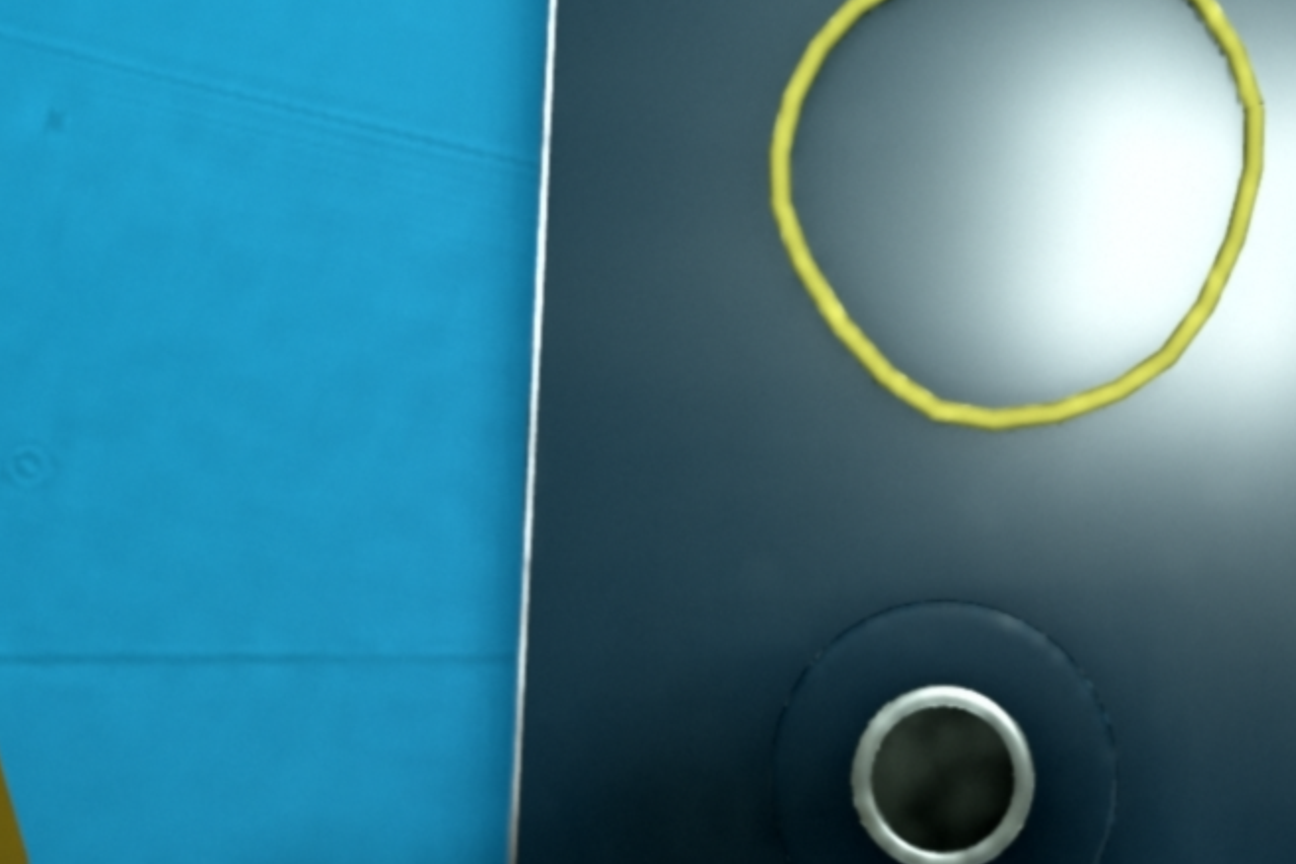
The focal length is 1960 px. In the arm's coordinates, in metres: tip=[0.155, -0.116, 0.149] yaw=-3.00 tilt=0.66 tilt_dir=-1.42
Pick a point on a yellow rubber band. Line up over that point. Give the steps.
Yellow rubber band: pixel (829, 38)
Where the gripper would land: (972, 714)
Offset right in the image ≈ -0.014 m
Offset up in the image ≈ 0.061 m
Image right, in the arm's axes = (cos(yaw), sin(yaw)) = (cos(-3.00), sin(-3.00)) = (-0.990, -0.141)
Image up, in the arm's axes = (-sin(yaw), cos(yaw)) = (0.141, -0.990)
Move = offset right × image right + offset up × image up = -0.014 × (-0.990, -0.141) + 0.061 × (0.141, -0.990) = (0.022, -0.058) m
Goal = tip + move = (0.155, -0.116) + (0.022, -0.058) = (0.177, -0.174) m
Distance to move = √(0.022² + (-0.058)²) = 0.062 m
Already lined up (within 0.02 m)? 0.062 ≥ 0.02, so no
